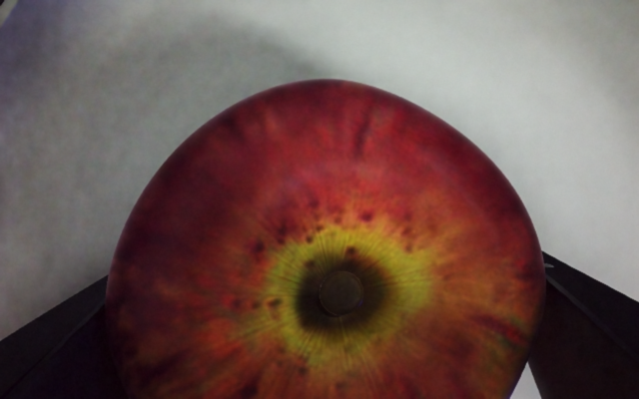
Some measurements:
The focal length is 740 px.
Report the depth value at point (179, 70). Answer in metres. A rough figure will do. 0.19 metres
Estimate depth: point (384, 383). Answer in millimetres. 99 millimetres
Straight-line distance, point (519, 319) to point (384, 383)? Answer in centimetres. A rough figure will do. 2 centimetres
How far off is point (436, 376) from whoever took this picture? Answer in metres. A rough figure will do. 0.10 metres
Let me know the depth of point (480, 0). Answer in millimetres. 192 millimetres
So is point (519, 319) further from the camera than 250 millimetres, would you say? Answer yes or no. no
